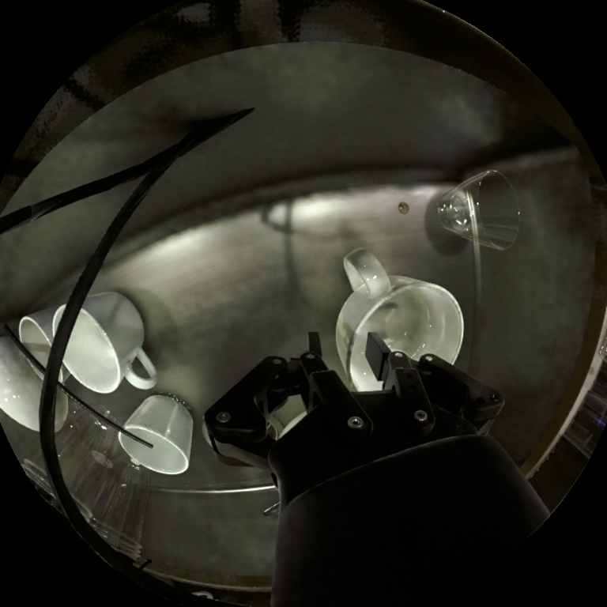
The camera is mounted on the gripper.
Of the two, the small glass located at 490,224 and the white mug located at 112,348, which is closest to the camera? the white mug
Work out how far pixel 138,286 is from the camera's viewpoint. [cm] 18.5 cm
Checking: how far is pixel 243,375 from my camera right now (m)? 0.236 m
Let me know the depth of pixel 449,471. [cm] 2.7 cm
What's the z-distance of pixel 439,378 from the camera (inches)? 4.4 in
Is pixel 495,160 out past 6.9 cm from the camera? yes
